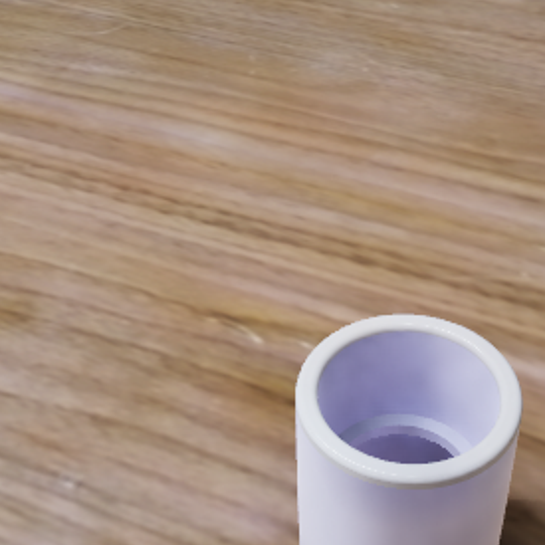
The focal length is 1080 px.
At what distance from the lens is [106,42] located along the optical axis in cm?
32.8

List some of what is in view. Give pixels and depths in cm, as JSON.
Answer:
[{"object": "white connector", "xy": [413, 405], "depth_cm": 18.1}]

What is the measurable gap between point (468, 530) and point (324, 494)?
2.2cm

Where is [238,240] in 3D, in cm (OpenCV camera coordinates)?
(-0.8, -0.7, 25.6)

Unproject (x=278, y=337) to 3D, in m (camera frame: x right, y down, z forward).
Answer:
(0.001, 0.014, 0.231)

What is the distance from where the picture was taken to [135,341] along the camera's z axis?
9.12 inches

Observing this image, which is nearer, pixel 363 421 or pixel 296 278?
pixel 363 421

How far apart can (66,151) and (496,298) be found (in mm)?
120

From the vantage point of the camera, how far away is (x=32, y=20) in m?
0.34

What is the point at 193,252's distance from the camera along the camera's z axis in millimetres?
253

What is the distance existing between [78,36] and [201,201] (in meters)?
0.09

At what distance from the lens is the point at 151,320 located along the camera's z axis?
0.24m

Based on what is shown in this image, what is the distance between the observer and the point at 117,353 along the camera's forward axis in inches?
9.02

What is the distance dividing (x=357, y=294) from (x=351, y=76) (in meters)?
0.09

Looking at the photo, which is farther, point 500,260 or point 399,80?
point 399,80

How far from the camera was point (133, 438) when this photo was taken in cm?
21.1

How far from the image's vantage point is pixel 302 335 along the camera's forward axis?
23.1 cm
